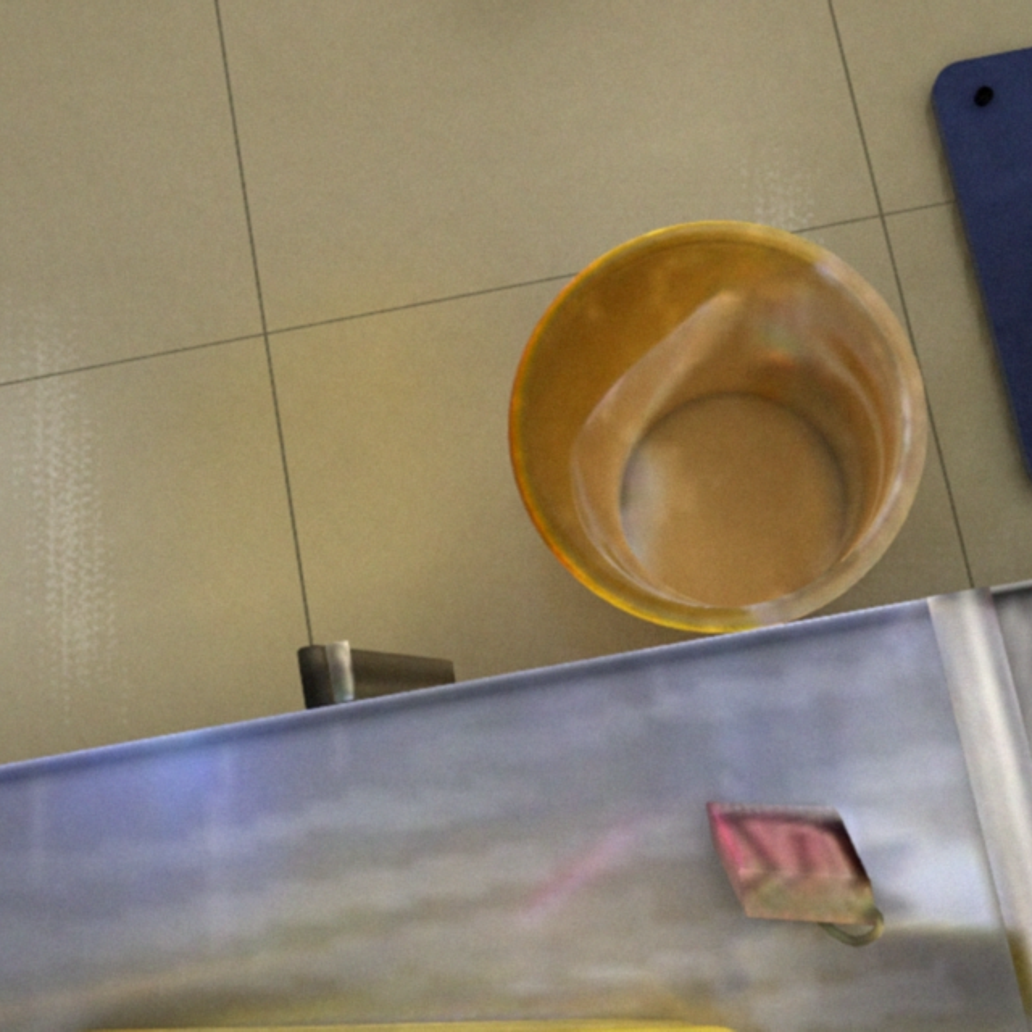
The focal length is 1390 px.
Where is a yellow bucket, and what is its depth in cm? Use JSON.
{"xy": [755, 447], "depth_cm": 128.0}
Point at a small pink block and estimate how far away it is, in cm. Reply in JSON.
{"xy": [824, 879], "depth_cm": 43.8}
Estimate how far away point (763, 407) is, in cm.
128.6
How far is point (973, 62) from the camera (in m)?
1.313
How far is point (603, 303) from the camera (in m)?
1.036
